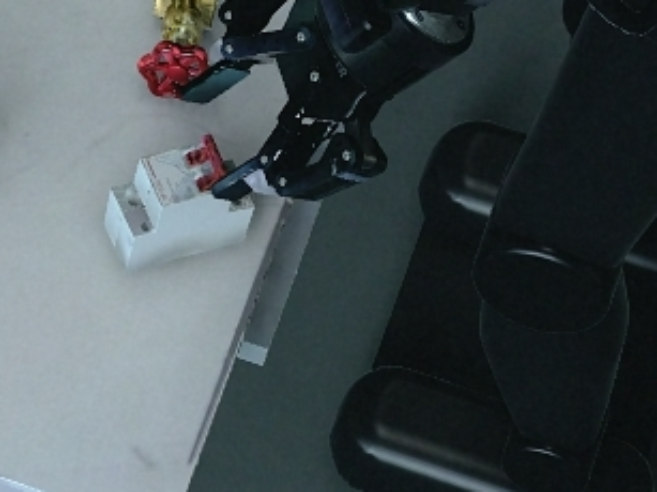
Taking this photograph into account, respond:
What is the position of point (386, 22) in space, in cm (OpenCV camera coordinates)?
(3.0, -11.8, 272.9)

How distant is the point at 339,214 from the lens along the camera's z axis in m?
3.888

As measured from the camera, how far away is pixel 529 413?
361.4 centimetres

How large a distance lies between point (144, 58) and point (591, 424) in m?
0.726

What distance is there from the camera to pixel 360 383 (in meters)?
3.736

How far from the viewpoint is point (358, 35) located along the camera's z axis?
8.944 ft

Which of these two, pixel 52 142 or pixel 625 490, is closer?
pixel 52 142

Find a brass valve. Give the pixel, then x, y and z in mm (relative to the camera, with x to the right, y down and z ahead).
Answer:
[189,20], at (-81, -131, 3020)

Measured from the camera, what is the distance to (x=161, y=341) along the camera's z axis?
9.634 ft

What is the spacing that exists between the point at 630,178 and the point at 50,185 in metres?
0.500

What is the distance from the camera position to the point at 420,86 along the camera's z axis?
3.960 metres

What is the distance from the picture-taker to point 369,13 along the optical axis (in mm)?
2722

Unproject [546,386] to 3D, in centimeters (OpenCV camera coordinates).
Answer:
(15.0, 9.6, 356.6)

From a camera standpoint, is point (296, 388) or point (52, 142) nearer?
point (52, 142)

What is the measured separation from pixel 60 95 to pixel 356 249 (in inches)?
34.82

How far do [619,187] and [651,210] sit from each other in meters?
0.039

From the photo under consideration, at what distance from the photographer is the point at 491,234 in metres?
3.458

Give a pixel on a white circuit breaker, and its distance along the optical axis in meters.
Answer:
(189, 223), 2.936 meters
